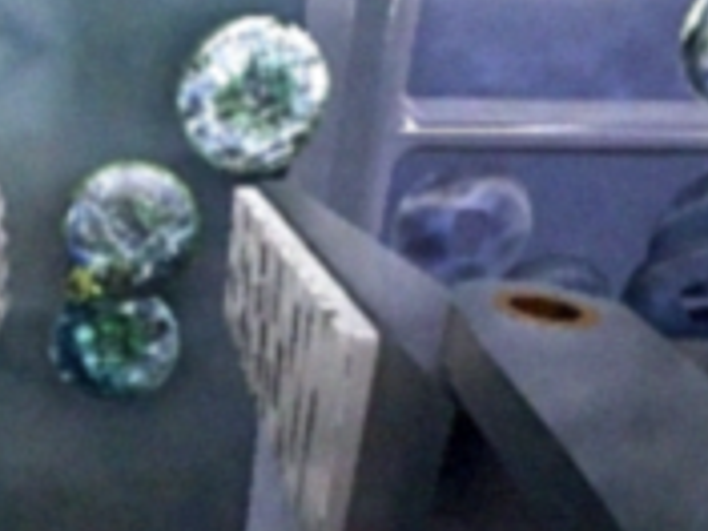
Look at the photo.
(1) How far from the camera would you say the spot at pixel column 368, row 436 is in cm?
Solution: 5.5 cm
(2) Report the depth value at the spot at pixel column 480, row 347. [cm]
Solution: 4.1 cm
(3) Hey, which is nearer the camera, the spot at pixel column 331, row 251 or the spot at pixel column 215, row 396?
Solution: The spot at pixel column 331, row 251
(4) Can you see whether the spot at pixel column 452, row 492 or the spot at pixel column 661, row 303 is farther from the camera?
Solution: The spot at pixel column 661, row 303
(5) What depth does the camera see the spot at pixel column 18, row 512 at in cm?
Solution: 14.3 cm
(6) Judging from the image, how far is the spot at pixel column 331, row 251 from the spot at pixel column 215, row 396 in cm?
Solution: 9.0 cm
